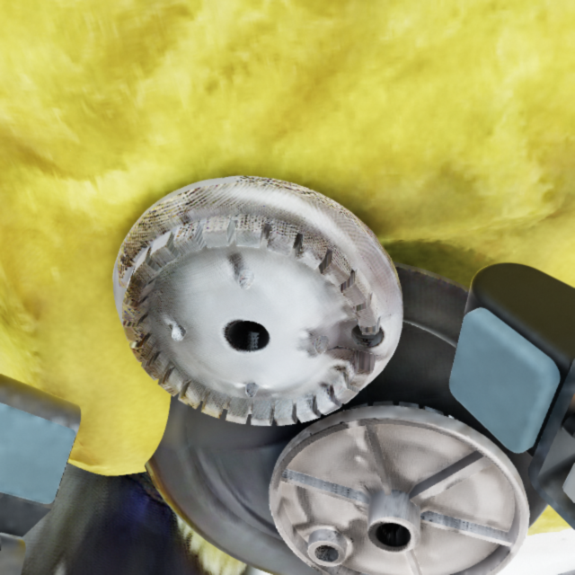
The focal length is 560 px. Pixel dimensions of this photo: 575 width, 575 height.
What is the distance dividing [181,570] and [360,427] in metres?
0.09

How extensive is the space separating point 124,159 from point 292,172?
0.04 m

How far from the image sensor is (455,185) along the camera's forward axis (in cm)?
13.1

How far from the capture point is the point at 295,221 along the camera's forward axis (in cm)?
11.7

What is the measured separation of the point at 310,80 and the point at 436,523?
12.8cm

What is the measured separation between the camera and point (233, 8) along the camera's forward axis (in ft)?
0.37

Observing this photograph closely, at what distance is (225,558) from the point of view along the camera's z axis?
0.21 metres

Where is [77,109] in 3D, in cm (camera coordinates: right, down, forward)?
(-4.5, -3.8, 11.9)

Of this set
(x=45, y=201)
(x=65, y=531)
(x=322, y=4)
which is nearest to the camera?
(x=322, y=4)

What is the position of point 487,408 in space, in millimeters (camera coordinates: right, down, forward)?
(35, 21, 99)

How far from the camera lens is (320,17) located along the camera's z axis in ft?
0.37

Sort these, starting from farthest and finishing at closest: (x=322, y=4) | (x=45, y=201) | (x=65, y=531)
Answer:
(x=65, y=531), (x=45, y=201), (x=322, y=4)

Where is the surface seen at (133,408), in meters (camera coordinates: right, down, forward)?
(-0.045, 0.035, 0.163)

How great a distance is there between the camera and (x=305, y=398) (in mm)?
146

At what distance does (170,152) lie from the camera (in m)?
0.12

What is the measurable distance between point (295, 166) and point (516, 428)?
0.239 ft

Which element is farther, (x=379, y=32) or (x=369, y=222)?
(x=369, y=222)

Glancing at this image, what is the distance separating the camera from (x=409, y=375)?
15.9 cm

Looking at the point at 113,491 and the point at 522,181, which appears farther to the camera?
the point at 113,491

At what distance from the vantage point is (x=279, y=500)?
17.4cm

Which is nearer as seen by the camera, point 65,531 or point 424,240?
point 424,240
